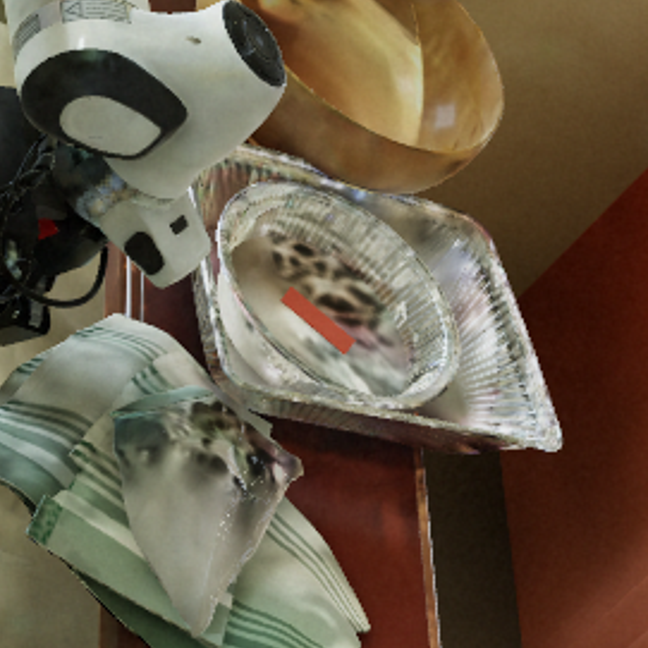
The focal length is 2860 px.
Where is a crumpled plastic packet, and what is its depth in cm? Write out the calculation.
Location: (187, 486)
Edge pixels: (112, 446), (253, 552)
Span in the image = √((253 - 112)² + (552 - 446)²) = 176 px
Physical span ≈ 12.7 cm
Depth = focal length · physical span / span in the image = 2860 · 12.7 / 176 = 206.4 cm
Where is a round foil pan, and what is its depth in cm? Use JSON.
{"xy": [359, 278], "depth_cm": 234.0}
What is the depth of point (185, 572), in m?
1.98
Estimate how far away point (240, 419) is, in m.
2.07
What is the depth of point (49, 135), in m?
1.89
